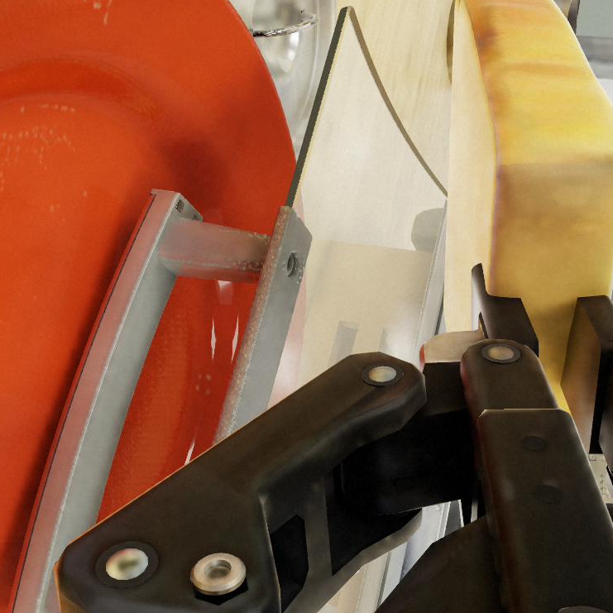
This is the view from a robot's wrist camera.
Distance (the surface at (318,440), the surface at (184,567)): 26 mm
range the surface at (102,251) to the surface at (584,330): 159 mm
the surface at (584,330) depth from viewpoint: 140 mm
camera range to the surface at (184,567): 86 mm
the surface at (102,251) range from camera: 253 mm
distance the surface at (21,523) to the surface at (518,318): 165 mm
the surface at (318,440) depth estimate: 106 mm
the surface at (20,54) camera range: 193 mm
